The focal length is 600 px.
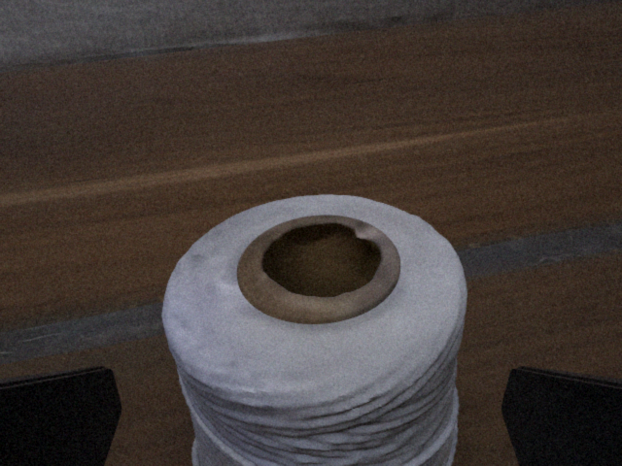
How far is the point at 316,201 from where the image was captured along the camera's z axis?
0.367 feet

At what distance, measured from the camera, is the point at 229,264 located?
98 millimetres

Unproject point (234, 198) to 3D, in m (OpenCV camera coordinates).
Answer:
(-0.037, -0.017, 0.289)

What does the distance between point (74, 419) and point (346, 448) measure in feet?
0.139

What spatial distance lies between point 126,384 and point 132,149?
163 mm

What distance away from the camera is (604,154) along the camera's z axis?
0.998ft

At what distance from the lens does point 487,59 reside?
40.4 cm

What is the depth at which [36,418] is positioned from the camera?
3.20 inches

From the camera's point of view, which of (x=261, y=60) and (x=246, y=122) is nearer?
(x=246, y=122)

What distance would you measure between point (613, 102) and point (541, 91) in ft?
0.132

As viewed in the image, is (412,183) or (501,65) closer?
(412,183)

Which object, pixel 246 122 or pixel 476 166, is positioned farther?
pixel 246 122

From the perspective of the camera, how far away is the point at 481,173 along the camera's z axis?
11.66 inches

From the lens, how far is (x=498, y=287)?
0.233 m

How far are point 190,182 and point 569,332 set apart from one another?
18.7 cm

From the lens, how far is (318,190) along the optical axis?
0.291 metres

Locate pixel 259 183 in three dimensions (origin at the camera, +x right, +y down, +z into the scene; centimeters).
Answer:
(-2.6, -2.5, 29.8)
